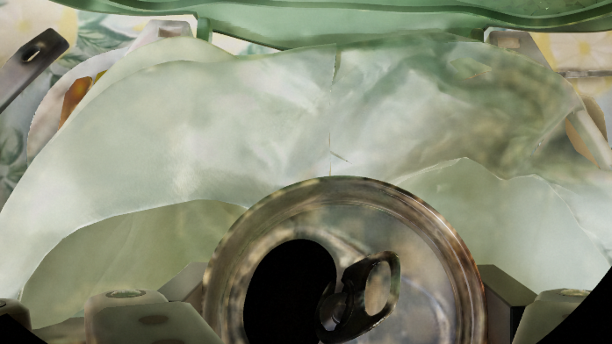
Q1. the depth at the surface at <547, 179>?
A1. ~9.5 in.

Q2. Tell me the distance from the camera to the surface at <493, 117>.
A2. ~9.3 in.

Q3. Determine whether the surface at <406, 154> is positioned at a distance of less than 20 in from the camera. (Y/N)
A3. Y.

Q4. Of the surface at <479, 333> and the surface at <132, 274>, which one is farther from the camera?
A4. The surface at <132, 274>.

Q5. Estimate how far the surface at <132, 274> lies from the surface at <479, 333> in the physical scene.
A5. ~9.5 in.

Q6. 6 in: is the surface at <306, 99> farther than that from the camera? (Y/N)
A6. Y.

